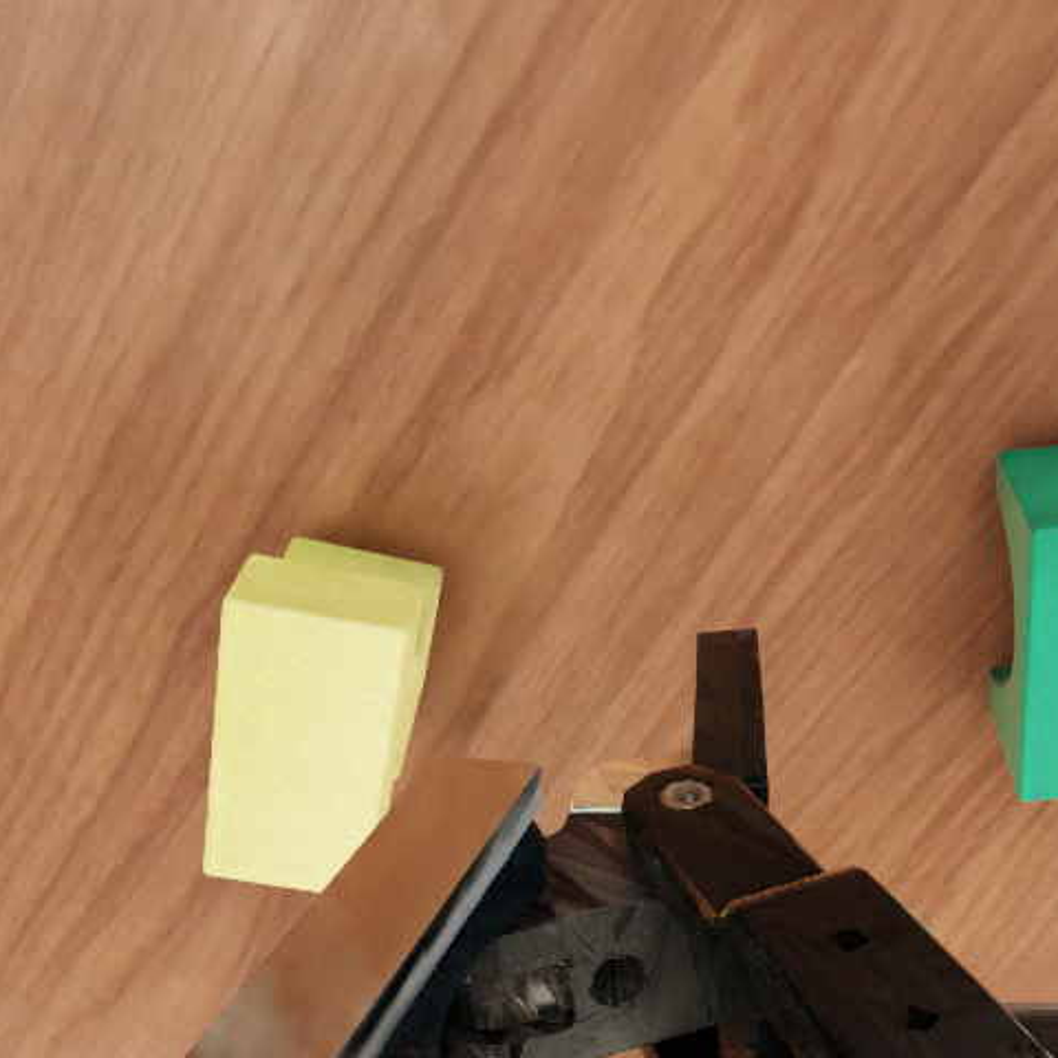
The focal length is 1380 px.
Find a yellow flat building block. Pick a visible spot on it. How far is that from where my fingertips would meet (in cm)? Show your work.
Where the fingertips would meet: pixel (989, 680), depth ≈ 17.1 cm
Yellow flat building block: pixel (309, 633), depth ≈ 21.6 cm
Ahead = object depth − fingertip depth = 21.6 − 17.1 = 4.5 cm
Right of the fingertips ≈ -9.7 cm
Down from the fingertips ≈ -0.2 cm
Total distance = √(ahead² + right² + down²) = √(4.5² + (-9.7)² + (-0.2)²) = 10.7 cm
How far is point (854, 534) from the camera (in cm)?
26.1
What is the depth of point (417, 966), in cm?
9.6
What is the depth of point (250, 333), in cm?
23.8
